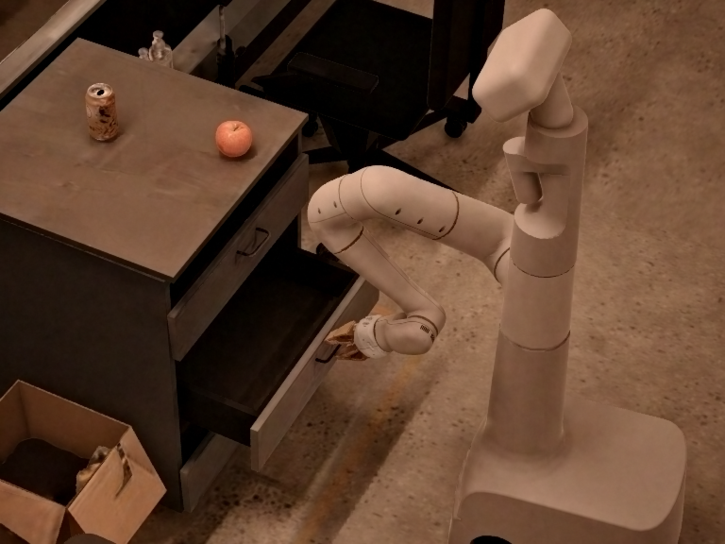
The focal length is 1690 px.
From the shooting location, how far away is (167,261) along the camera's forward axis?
351.9 centimetres

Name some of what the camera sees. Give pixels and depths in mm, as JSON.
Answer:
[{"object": "apple", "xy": [234, 139], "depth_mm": 3708}, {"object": "orange patterned can", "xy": [107, 128], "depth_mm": 3758}]

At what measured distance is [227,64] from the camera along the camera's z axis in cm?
461.6

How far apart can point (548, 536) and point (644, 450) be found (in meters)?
0.30

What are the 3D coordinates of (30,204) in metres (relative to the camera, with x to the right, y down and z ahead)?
(-0.712, -0.145, 3.631)

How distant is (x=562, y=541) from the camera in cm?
387.8

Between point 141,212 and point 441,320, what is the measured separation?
0.69m

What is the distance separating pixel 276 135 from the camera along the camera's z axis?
12.530 feet

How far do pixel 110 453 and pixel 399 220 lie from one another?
880 mm

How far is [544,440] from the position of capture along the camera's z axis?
151.36 inches

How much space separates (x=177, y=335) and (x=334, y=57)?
1.31 m

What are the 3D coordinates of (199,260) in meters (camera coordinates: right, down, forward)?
(-0.372, -0.027, 3.861)

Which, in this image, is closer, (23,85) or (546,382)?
(546,382)

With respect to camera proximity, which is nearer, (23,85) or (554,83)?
(554,83)

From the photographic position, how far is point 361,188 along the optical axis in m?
3.42

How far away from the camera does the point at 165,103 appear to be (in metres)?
3.89

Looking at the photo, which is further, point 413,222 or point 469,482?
point 469,482

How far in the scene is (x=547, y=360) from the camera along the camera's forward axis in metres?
3.67
